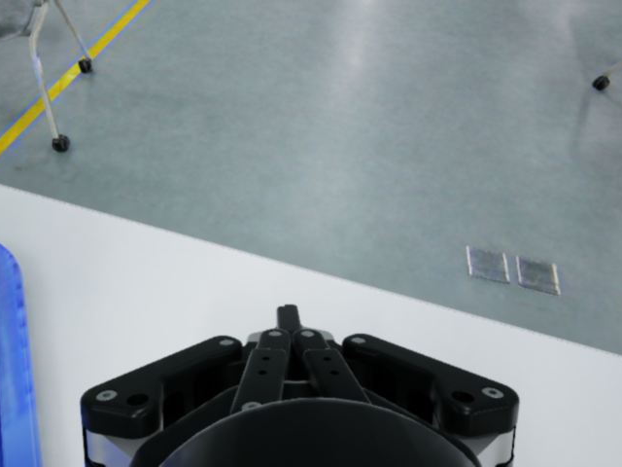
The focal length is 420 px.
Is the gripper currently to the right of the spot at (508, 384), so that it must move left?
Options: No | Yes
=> No
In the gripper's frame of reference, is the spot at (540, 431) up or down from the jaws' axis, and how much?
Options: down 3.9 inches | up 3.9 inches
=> down 3.9 inches
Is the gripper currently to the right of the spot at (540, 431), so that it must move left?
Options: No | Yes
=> No
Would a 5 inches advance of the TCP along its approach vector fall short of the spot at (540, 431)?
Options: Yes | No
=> No
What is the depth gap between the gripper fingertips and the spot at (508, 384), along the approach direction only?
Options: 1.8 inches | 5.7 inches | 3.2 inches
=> 3.2 inches
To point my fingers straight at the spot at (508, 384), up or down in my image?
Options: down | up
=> down
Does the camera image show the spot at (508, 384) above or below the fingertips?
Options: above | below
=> below
